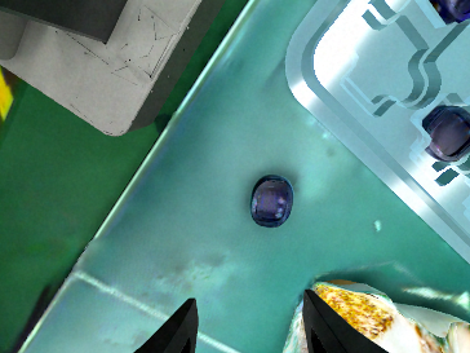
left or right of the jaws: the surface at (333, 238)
The surface at (333, 238)? right.
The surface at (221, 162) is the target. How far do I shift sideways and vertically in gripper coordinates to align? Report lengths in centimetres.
Move 1.4cm left and 4.8cm up.
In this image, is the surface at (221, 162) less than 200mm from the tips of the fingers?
Yep.
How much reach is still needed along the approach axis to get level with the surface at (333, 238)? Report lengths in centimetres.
Estimated 5.6cm.
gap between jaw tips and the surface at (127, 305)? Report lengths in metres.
It measures 0.119m.
